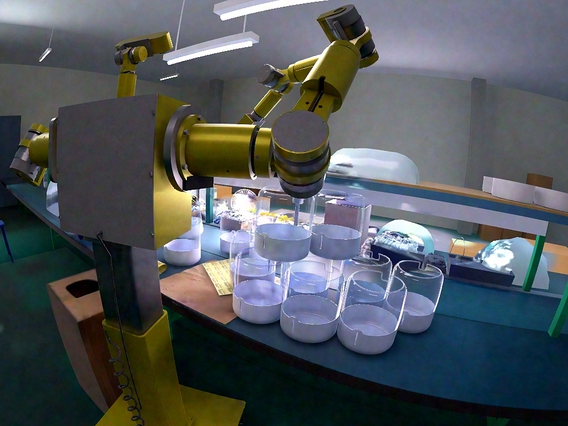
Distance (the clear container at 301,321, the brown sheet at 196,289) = 45.5 cm.
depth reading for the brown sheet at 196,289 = 99.2 cm.
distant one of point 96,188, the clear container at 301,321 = The clear container at 301,321.
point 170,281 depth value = 102.7 cm.
